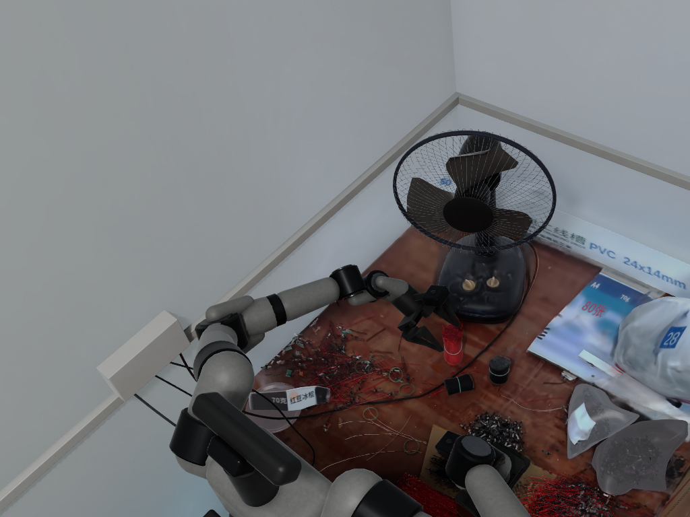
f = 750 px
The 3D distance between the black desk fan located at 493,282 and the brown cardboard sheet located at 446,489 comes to 0.51 m.
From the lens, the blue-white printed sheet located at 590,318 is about 1.76 m away.
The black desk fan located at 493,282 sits 1.80 m from the camera.
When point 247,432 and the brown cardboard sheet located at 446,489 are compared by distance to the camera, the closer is point 247,432.
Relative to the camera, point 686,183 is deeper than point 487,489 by 0.55 m.
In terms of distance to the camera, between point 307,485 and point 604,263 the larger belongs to point 604,263.
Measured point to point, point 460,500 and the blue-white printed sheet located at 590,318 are 0.68 m apart.
